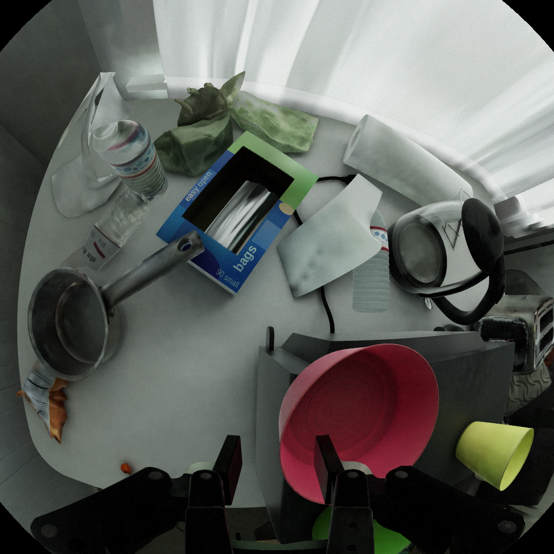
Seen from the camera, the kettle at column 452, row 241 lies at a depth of 10.9 inches.
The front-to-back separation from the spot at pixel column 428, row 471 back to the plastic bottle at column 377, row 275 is 6.8 inches.
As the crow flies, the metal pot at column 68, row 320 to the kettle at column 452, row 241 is 23.5 inches.
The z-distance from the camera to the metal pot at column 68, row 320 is 11.8 inches.
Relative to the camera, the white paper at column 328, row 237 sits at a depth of 14.5 inches.
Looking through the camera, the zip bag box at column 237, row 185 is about 15.1 inches away.
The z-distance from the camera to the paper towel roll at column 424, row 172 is 14.1 inches.
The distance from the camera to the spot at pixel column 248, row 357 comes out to 14.1 inches.
